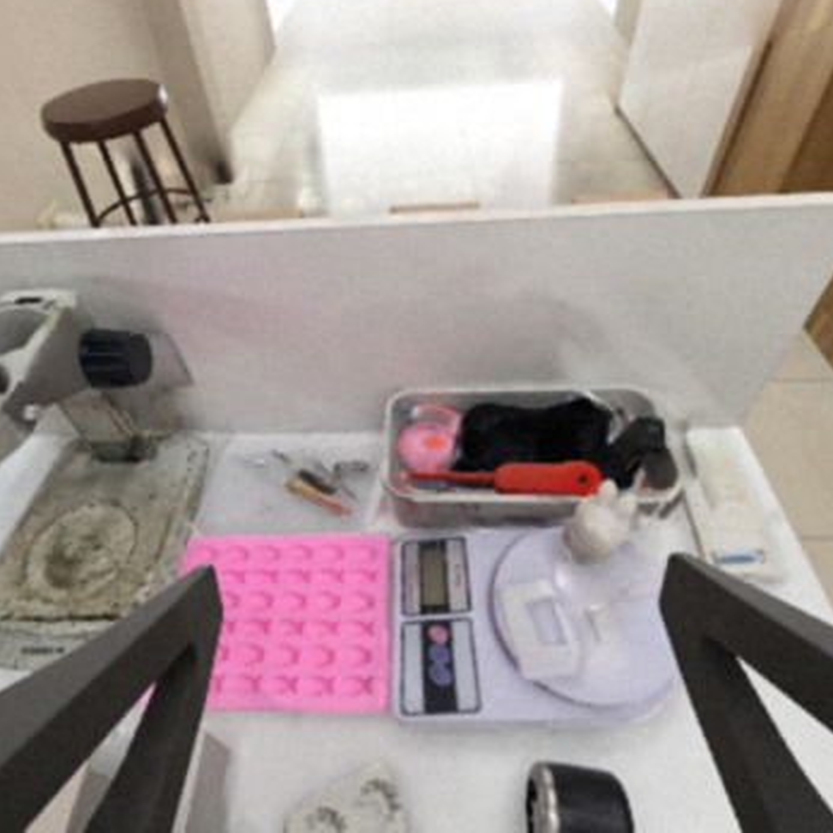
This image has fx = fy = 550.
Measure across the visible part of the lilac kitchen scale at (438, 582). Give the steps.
Real size ≈ 14.9 cm
Opposite edges: (531, 528), (531, 729)
Size in pixels = 729 - 528 = 201 px
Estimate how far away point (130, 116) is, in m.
1.289
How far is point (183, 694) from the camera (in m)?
0.097
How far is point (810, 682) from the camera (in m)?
0.070
